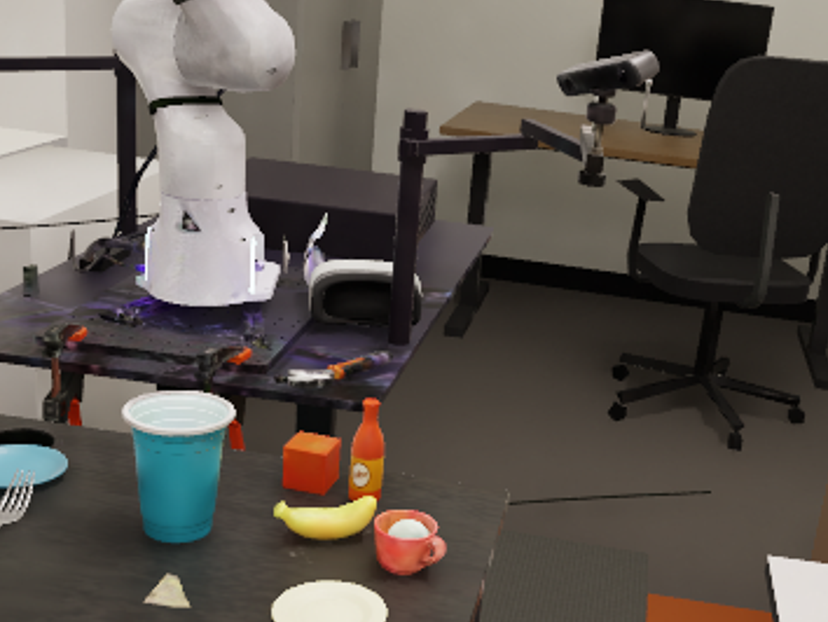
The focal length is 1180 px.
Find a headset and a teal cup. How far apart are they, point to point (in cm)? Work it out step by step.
Headset: at (345, 279), depth: about 165.7 cm
Teal cup: at (183, 515), depth: about 108.9 cm
Difference in the image plane: about 26.9 cm
Depth difference = 165.7 - 108.9 = 56.8 cm
Distance = sqrt(difference in the image plane^2 + depth difference^2) = sqrt(26.9^2 + 56.8^2) = 62.8 cm
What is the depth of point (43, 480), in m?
1.166
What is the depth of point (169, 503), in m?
1.081
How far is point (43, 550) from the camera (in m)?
1.063
